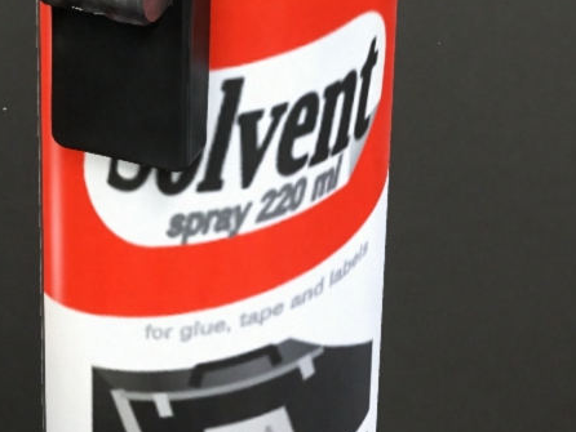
The camera's distance to the spot at 25,271 comes out to 65.7 cm.
The distance from the camera to the spot at 14,204 is 68.0 cm.
From the viewpoint of this photo, the spot at 501,187 is 69.3 cm away.
Taking the spot at 187,146 as the reference, the spot at 452,387 is farther away by 19.5 cm.
From where the picture was taken, the spot at 381,130 is about 45.4 cm away.
The direct distance between the spot at 452,387 and the spot at 14,204 works out to 11.5 cm.
As the crow flies, the spot at 25,271 to the spot at 187,146 is 23.3 cm.
The distance of the spot at 501,187 from the spot at 381,130 is about 24.1 cm.
